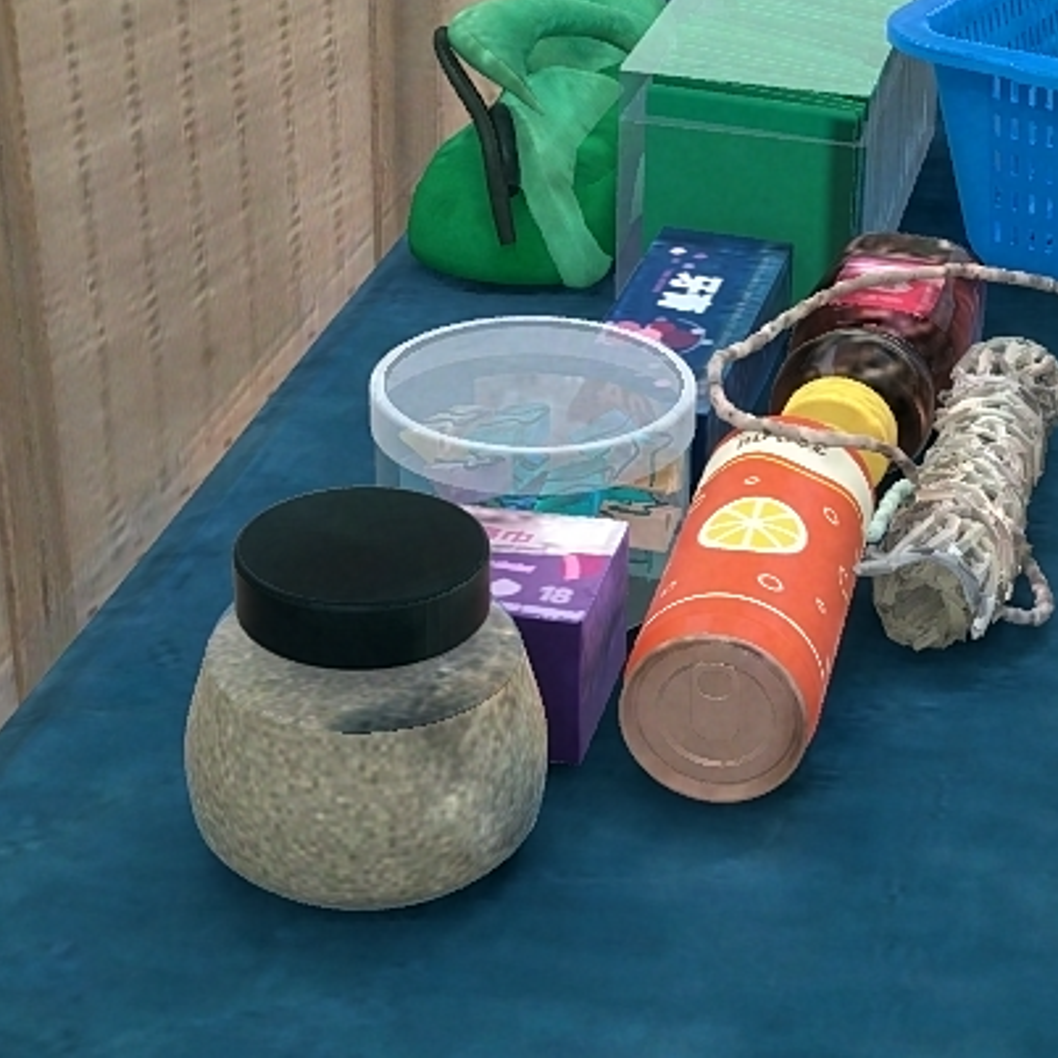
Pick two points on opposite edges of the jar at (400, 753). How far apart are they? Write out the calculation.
Physical span ~ 9.4 cm
Edges: (184, 760), (547, 749)
Apparent span = sqrt((547 - 184)**2 + (760 - 749)**2) = 363 px
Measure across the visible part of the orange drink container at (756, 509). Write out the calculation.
Physical span ~ 5.5 cm
Edges: (655, 591), (839, 641)
Apparent span = sqrt((839 - 655)**2 + (641 - 591)**2) = 191 px
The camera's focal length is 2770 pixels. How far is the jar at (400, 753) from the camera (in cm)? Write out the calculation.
Distance = focal length * physical span / apparent span = 2770 * 9.4 / 363 = 71.7 cm
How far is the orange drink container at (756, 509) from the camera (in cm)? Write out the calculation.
Distance = focal length * physical span / apparent span = 2770 * 5.5 / 191 = 79.8 cm
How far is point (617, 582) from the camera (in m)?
0.814
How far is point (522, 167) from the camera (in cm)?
109.4
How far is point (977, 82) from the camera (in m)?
1.073
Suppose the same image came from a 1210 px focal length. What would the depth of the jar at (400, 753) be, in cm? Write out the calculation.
Distance = focal length * physical span / apparent span = 1210 * 9.4 / 363 = 31.3 cm
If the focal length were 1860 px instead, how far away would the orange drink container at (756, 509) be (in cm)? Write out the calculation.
Distance = focal length * physical span / apparent span = 1860 * 5.5 / 191 = 53.6 cm
